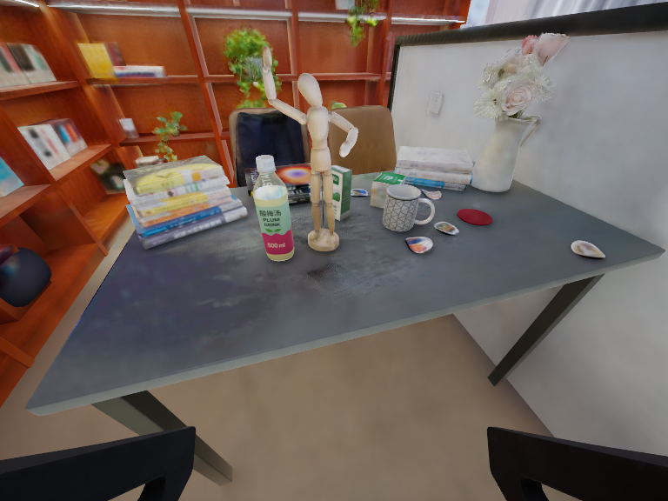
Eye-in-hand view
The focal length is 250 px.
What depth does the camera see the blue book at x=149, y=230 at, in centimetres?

roughly 54.1cm

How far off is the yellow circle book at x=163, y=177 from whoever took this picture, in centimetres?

roughly 58.8cm

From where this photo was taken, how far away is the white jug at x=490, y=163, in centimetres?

roughly 74.5cm

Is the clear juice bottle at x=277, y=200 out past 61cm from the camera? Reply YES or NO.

NO

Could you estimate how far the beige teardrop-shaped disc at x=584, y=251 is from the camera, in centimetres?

roughly 53.3cm

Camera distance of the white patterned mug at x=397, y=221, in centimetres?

roughly 58.6cm

